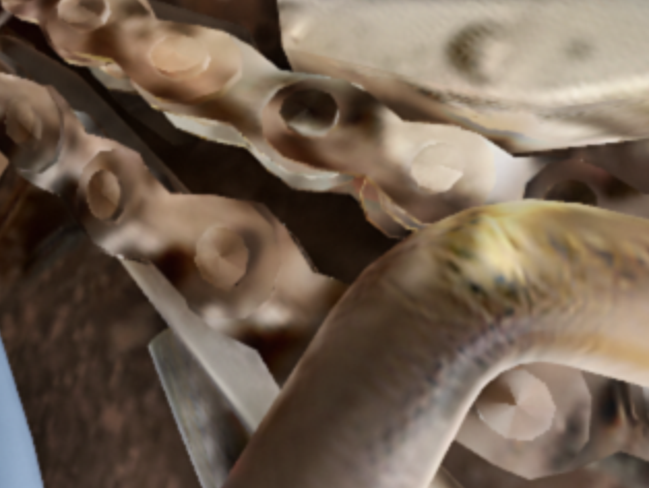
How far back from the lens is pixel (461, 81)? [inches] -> 2.5 in
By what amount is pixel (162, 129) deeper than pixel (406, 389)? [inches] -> 2.2 in
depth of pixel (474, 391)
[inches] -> 1.3 in
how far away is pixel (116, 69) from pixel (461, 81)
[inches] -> 2.2 in
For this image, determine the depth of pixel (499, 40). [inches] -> 2.5 in
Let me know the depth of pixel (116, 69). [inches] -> 2.6 in
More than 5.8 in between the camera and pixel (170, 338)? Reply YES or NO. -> NO
